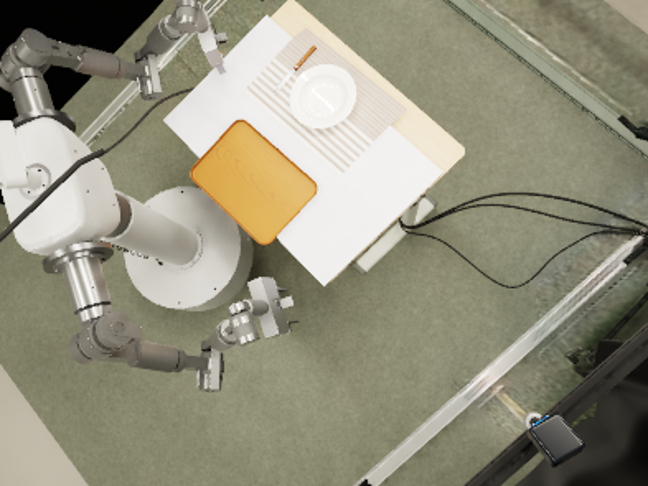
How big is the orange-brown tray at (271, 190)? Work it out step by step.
Physical size ≈ 37.7 cm
Opposite edges: (213, 143), (293, 218)
Size in the image = sqrt((293 - 213)^2 + (218 - 143)^2) = 110 px
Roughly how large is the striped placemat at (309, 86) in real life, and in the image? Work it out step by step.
Physical size ≈ 44.1 cm
Opposite edges: (275, 56), (372, 142)
Size in the image = sqrt((372 - 275)^2 + (142 - 56)^2) = 130 px
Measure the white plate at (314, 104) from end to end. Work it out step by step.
Physical size ≈ 20.7 cm
Opposite edges: (290, 96), (355, 96)
Size in the image = 355 - 290 = 65 px
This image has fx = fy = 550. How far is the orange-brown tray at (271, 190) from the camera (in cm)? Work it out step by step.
Depth = focal length * physical size / size in the image = 550 * 37.7 / 110 = 188.5 cm
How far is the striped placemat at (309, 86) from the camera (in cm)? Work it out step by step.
Depth = focal length * physical size / size in the image = 550 * 44.1 / 130 = 186.6 cm
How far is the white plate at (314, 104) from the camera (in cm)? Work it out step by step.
Depth = focal length * physical size / size in the image = 550 * 20.7 / 65 = 175.2 cm
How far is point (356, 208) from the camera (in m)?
1.710
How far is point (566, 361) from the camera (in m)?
2.133
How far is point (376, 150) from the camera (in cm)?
171.9
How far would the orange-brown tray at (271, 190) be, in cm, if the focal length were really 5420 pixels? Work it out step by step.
Depth = focal length * physical size / size in the image = 5420 * 37.7 / 110 = 1857.6 cm
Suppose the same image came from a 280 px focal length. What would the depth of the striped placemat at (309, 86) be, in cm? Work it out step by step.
Depth = focal length * physical size / size in the image = 280 * 44.1 / 130 = 95.0 cm
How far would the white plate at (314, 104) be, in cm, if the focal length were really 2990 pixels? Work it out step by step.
Depth = focal length * physical size / size in the image = 2990 * 20.7 / 65 = 952.2 cm
